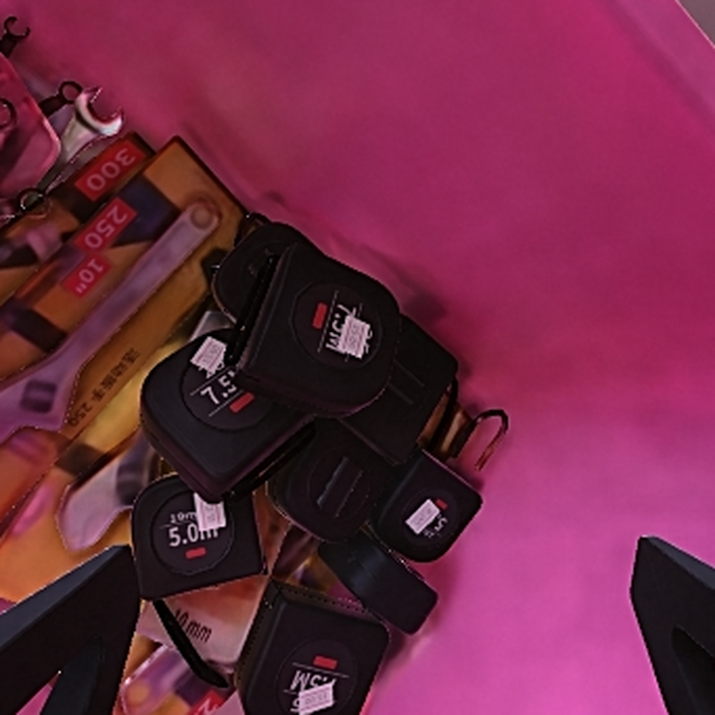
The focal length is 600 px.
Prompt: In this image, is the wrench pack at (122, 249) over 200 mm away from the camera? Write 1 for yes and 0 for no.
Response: 1

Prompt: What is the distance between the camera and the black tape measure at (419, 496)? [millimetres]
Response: 411 mm

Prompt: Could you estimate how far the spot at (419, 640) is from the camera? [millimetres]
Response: 408 mm

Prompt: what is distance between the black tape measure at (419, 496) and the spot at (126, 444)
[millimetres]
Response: 191 mm

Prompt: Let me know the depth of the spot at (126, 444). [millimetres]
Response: 380 mm

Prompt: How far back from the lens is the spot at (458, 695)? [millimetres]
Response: 358 mm

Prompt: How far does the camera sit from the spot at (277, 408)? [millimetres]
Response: 349 mm

